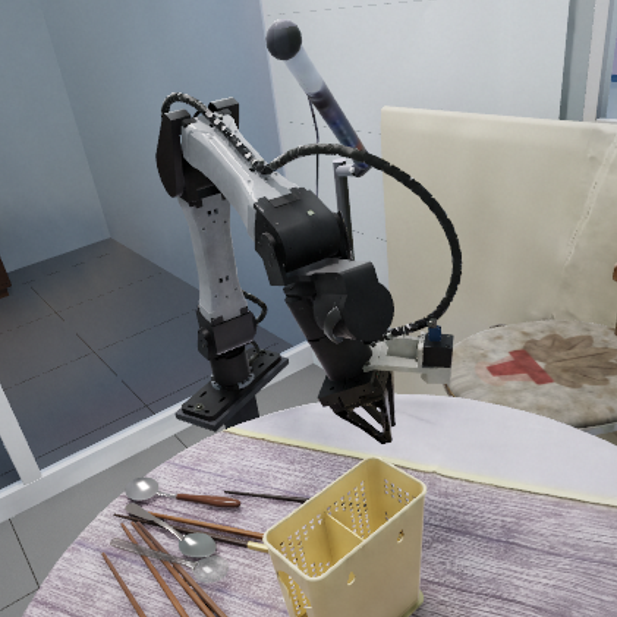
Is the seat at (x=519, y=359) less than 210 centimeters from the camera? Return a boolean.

True

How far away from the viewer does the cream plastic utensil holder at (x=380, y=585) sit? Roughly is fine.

56 centimeters

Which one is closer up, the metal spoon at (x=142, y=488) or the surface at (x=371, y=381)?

The surface at (x=371, y=381)

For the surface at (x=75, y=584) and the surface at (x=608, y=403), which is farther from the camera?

The surface at (x=608, y=403)

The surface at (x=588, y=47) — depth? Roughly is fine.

122 centimeters

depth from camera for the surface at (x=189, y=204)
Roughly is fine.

82 centimeters

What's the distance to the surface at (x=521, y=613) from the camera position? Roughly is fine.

60 centimeters

